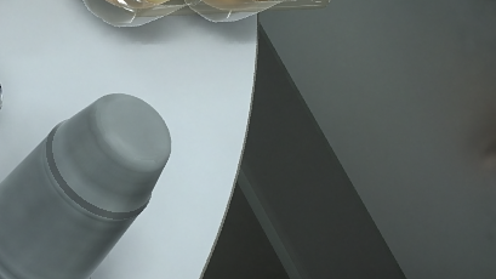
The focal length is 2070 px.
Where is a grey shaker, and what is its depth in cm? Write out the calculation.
Pixel: (107, 157)
Endpoints: (29, 154), (117, 242)
Size in the image = sqrt((117 - 29)^2 + (242 - 154)^2) = 124 px
Physical size ≈ 3.9 cm
Distance = focal length * physical size / size in the image = 2070 * 3.9 / 124 = 65.1 cm
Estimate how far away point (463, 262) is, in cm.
169.4
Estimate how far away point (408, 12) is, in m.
1.721
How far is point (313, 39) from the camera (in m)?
1.805
